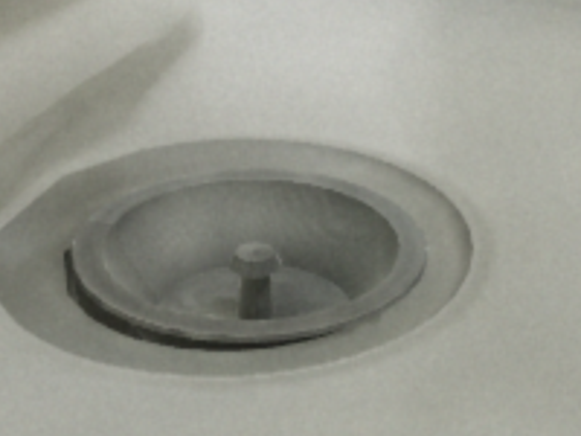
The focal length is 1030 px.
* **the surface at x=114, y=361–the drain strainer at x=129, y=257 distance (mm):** 46
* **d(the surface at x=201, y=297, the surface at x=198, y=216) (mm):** 21
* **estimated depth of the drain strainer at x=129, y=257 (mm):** 225
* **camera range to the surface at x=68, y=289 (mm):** 206
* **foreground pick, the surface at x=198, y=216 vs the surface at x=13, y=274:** surface at x=13, y=274
